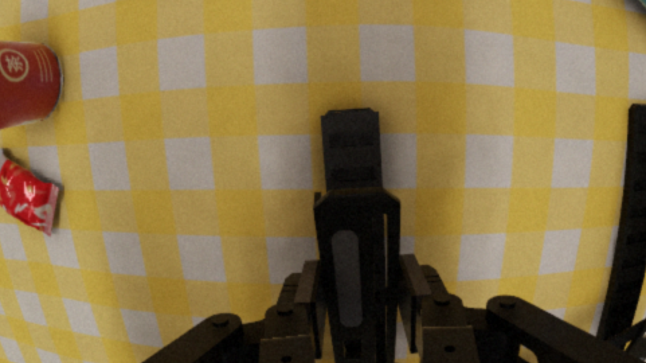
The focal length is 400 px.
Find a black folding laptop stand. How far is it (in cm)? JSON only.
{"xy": [360, 335], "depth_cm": 16.3}
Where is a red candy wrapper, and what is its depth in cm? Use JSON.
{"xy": [14, 194], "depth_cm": 19.4}
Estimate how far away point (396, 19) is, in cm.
18.7
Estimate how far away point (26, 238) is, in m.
0.22
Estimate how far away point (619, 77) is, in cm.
18.8
